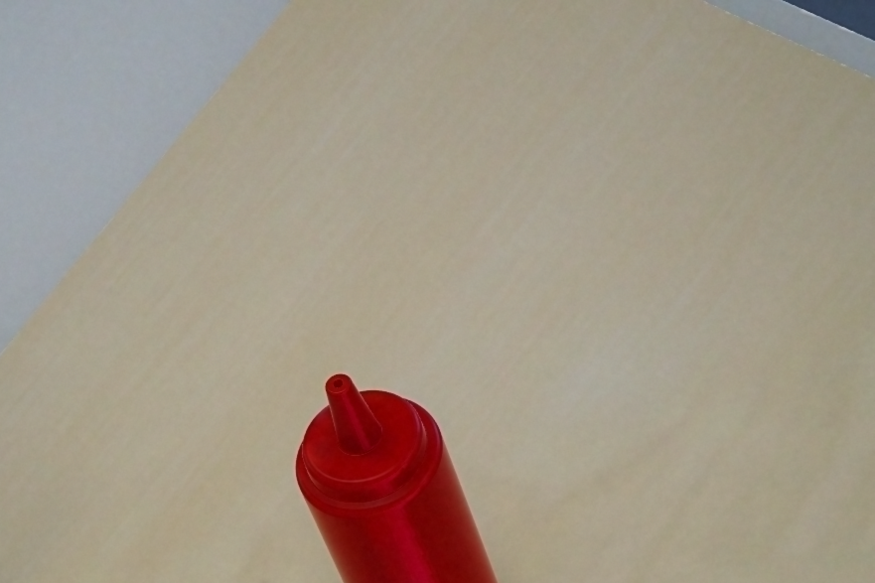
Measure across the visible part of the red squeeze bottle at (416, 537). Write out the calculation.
Physical size ≈ 3.4 cm
Opposite edges: (337, 569), (472, 515)
Size in pixels = √((472 − 337)² + (569 − 515)²) = 145 px
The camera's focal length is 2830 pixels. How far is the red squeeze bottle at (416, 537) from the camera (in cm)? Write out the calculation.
Distance = focal length × physical size ÷ size in pixels = 2830 × 3.4 ÷ 145 = 66.4 cm
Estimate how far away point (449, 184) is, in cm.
79.0
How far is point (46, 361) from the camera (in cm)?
79.9
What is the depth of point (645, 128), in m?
0.78
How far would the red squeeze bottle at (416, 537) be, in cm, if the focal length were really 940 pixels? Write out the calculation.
Distance = focal length × physical size ÷ size in pixels = 940 × 3.4 ÷ 145 = 22.0 cm
